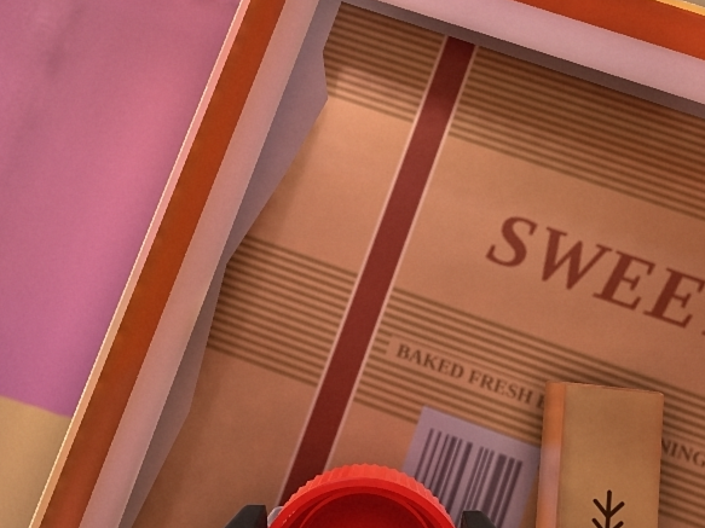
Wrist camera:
At what distance from the camera does pixel (137,348) appear? Answer in a sentence.
=> It's roughly 5.2 inches from the lens.
At what distance from the camera does pixel (525,47) appear? Answer in a sentence.
=> It's roughly 6.3 inches from the lens.
At what distance from the camera does pixel (498,12) appear? Answer in a sentence.
=> It's roughly 5.9 inches from the lens.
At what distance from the camera does pixel (657,413) appear? Answer in a sentence.
=> It's roughly 5.2 inches from the lens.
At what distance from the camera does pixel (129,424) appear? Answer in a sentence.
=> It's roughly 5.5 inches from the lens.
At what distance from the camera does pixel (548,524) appear? Answer in a sentence.
=> It's roughly 5.3 inches from the lens.
Estimate the real-world distance between pixel (137,348) and pixel (129,424). Answer in a sentence.
=> It's about 0.7 inches.
